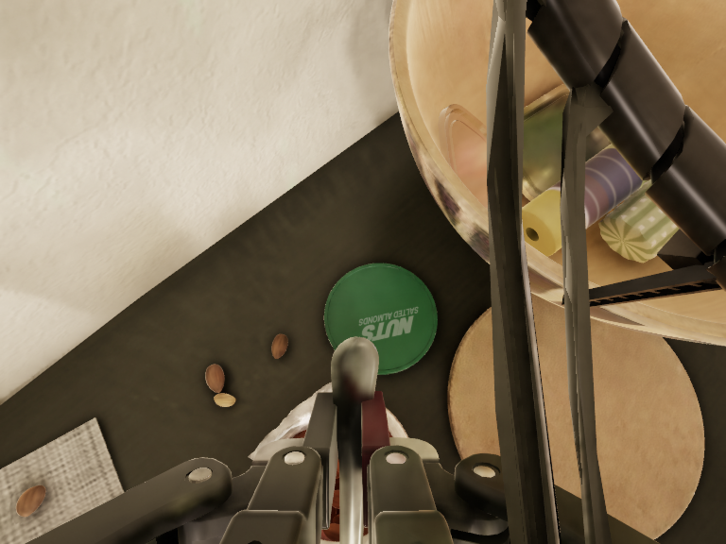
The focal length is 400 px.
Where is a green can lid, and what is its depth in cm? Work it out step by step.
Location: (406, 314)
Endpoints: (332, 287), (431, 344)
Span in the image = sqrt((431 - 332)**2 + (344 - 287)**2) = 114 px
Physical span ~ 8.8 cm
Distance = focal length * physical span / span in the image = 400 * 8.8 / 114 = 30.9 cm
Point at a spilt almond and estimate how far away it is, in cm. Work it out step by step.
Location: (216, 377)
Endpoints: (211, 364), (218, 392)
Span in the image = sqrt((218 - 211)**2 + (392 - 364)**2) = 29 px
Physical span ~ 2.1 cm
Distance = focal length * physical span / span in the image = 400 * 2.1 / 29 = 29.0 cm
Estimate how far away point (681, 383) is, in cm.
29.8
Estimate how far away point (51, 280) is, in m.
0.243
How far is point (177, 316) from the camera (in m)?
0.315
